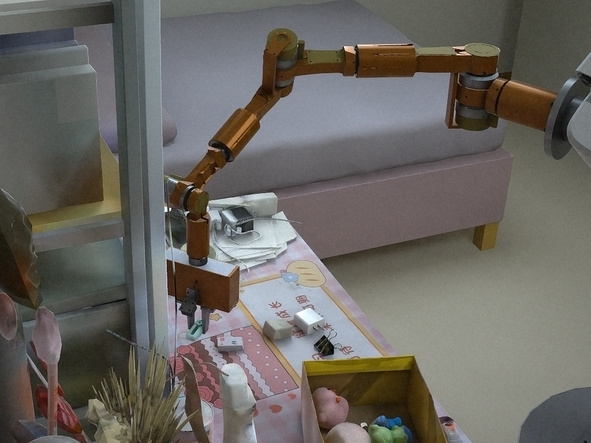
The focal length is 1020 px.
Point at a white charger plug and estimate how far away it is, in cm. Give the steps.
Position in the image: (311, 322)
Endpoints: (298, 312), (319, 329)
Size in the image = √((319 - 298)² + (329 - 312)²) = 27 px
Actual size ≈ 5.7 cm
Distance from the camera = focal length · actual size / size in the image = 1020 · 5.7 / 27 = 215.3 cm
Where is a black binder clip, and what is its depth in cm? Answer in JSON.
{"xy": [324, 344], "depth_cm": 204.4}
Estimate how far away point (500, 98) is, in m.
2.003
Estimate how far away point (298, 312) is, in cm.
211.4
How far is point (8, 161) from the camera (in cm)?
122.8
